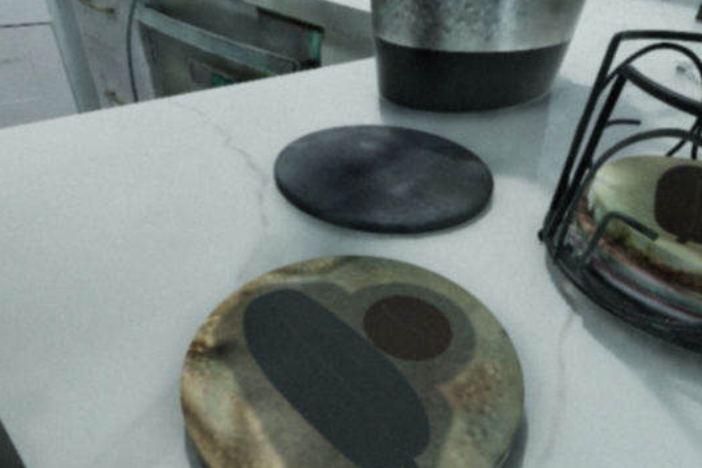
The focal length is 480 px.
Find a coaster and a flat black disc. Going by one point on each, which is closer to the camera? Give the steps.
Coaster: pixel (337, 363), depth ≈ 13.5 cm
Flat black disc: pixel (390, 199), depth ≈ 21.7 cm
Comparison: 13.5 < 21.7
Closer to the camera: coaster
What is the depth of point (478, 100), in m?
0.329
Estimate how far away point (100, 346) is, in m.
0.144
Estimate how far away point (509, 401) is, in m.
0.129
